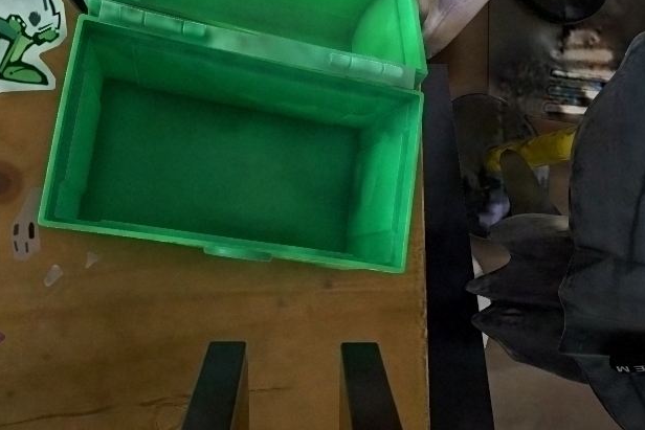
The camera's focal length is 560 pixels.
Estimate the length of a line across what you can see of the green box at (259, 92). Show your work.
Real size ≈ 14.2 cm
Opposite edges: (67, 70), (422, 111)
Size in the image = √((422 − 67)² + (111 − 70)²) = 357 px
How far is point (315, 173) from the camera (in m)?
0.278
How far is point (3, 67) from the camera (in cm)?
24.8
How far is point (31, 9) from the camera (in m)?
0.255
